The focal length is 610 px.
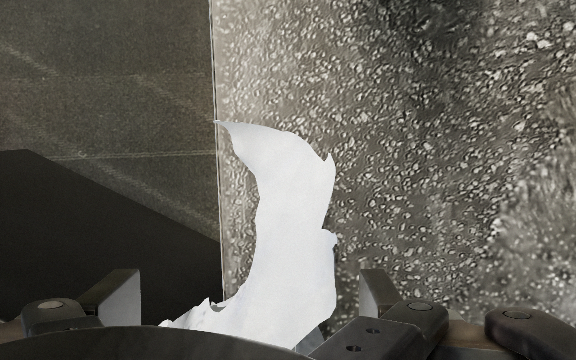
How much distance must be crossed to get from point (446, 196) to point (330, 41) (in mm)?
86

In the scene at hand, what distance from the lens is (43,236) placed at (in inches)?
26.04

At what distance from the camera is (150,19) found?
1097 mm

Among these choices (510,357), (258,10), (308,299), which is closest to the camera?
(510,357)

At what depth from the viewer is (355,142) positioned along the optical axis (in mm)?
269

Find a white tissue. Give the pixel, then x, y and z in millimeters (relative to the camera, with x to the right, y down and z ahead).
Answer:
[277,307], at (-4, 44, 209)

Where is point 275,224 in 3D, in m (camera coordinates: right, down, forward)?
(-0.005, 0.017, 0.227)

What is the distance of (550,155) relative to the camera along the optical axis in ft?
0.902

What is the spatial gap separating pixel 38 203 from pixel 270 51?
0.598 metres

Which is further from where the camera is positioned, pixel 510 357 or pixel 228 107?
pixel 228 107

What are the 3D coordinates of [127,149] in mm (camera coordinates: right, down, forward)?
(-294, -56, 1112)

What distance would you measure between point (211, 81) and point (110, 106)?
19.0 centimetres

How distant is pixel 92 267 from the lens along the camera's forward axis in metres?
0.644

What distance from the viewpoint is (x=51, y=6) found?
3.556 feet

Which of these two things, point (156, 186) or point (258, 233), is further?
point (156, 186)

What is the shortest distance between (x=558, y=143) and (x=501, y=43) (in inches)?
2.06

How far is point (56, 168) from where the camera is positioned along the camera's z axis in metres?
1.022

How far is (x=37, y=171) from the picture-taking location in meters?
0.933
